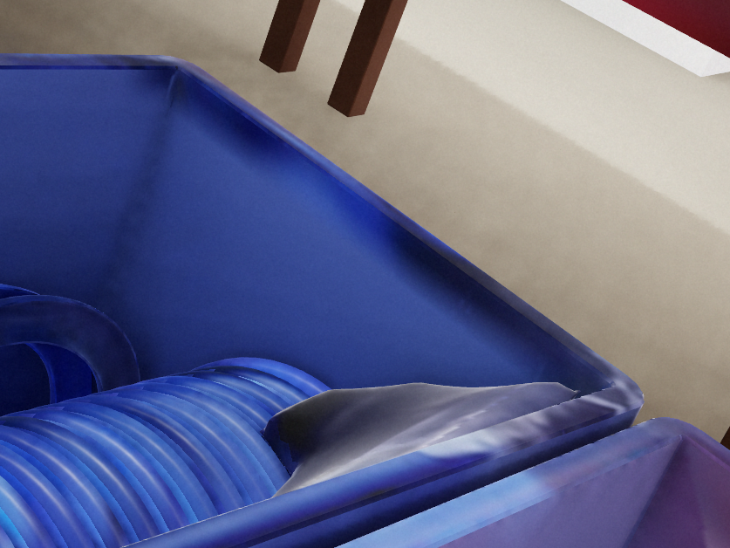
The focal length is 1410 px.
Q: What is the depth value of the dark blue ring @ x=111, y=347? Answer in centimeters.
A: 109 cm, roughly.
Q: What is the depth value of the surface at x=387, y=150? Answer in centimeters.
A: 232 cm, roughly.
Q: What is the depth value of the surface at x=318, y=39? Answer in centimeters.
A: 269 cm, roughly.
